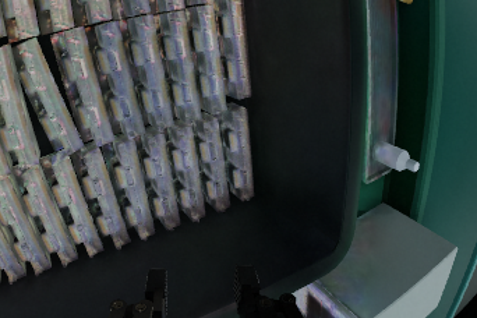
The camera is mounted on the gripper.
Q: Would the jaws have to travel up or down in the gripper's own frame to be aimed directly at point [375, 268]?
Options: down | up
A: down
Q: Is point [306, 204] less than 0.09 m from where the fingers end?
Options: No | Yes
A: No
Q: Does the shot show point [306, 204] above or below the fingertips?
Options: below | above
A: above
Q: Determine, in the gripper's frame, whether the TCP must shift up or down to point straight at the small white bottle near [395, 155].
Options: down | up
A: down
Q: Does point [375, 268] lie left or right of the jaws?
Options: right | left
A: right
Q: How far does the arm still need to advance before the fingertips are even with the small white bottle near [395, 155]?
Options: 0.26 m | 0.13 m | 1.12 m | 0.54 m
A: 0.26 m
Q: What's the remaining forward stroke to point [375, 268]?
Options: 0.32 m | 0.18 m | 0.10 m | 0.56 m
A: 0.18 m
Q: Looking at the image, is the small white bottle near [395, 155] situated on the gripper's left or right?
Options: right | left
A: right
